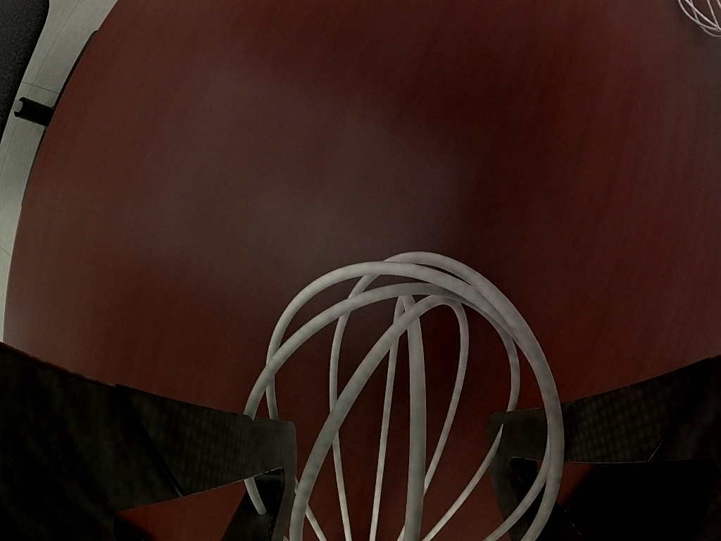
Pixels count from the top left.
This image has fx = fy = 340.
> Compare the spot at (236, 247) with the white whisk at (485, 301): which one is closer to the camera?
the white whisk at (485, 301)
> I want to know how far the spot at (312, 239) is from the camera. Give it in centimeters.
9.4 centimeters
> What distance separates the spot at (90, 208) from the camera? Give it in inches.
3.5 inches
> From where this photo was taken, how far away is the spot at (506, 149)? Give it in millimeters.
93 millimeters
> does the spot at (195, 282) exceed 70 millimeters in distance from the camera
yes
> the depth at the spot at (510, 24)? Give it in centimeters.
8.9 centimeters
